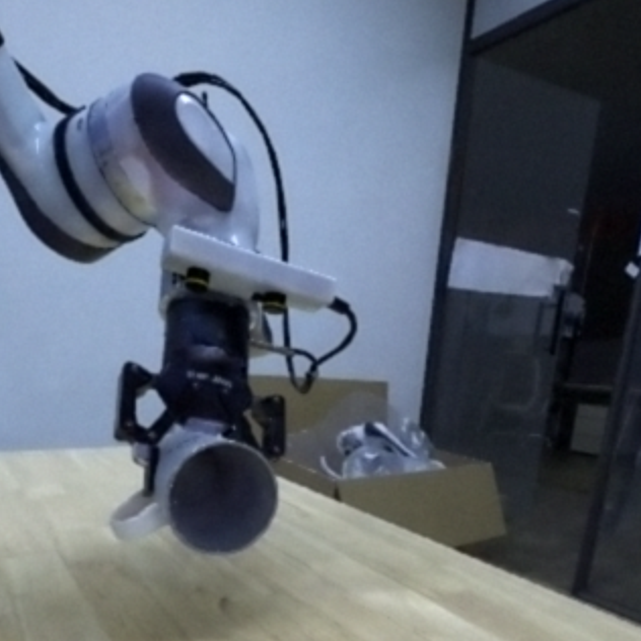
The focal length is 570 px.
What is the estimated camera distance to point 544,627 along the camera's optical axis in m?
0.40

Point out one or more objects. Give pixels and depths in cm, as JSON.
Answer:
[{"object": "white mug", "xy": [199, 469], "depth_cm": 49.3}]

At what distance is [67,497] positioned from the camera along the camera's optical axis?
0.67m

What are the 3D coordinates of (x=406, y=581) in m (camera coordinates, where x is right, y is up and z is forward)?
(0.081, -0.238, 0.471)

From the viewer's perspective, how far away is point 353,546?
55.6 centimetres

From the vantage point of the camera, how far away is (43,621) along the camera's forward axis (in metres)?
0.35

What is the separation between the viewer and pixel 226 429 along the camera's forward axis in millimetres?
479

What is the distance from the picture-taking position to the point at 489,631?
15.05 inches

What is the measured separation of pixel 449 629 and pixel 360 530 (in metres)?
0.24

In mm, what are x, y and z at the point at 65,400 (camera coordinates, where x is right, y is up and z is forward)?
(-860, -302, 1897)

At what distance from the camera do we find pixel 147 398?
206.1cm

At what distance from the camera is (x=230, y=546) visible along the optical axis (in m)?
0.39
